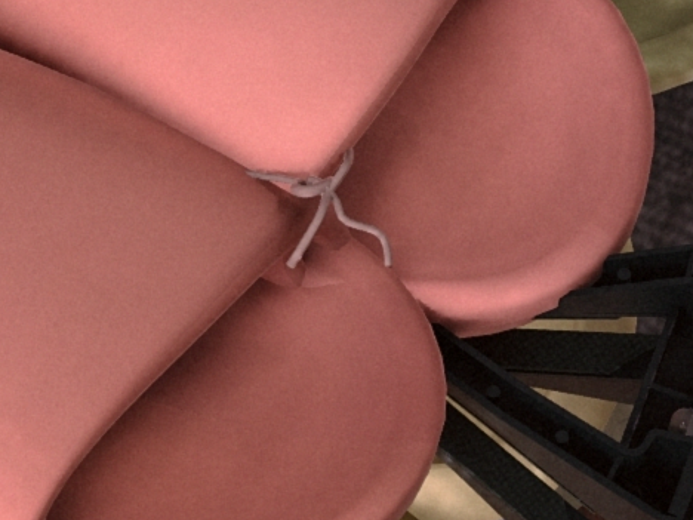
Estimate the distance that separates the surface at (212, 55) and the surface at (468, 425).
About 0.098 meters
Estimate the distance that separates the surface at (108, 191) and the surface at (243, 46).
About 0.046 meters
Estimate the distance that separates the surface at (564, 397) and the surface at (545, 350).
About 0.136 meters
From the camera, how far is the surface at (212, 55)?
About 1.154 meters
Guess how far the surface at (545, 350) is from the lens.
About 1.193 meters
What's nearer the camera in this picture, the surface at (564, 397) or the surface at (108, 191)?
The surface at (108, 191)
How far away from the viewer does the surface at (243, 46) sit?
About 1.155 meters
